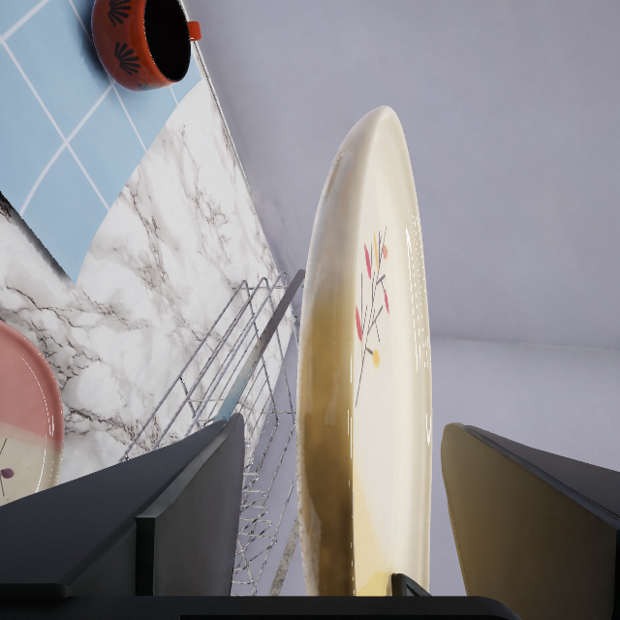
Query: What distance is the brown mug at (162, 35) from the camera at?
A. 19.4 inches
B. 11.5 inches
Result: A
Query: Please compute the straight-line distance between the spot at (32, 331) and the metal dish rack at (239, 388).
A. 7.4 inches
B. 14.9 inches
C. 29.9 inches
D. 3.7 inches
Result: A
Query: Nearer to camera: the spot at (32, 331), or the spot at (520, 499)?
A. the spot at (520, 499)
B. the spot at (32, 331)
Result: A
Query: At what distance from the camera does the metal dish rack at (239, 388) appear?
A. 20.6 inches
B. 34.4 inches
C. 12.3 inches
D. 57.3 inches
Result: A
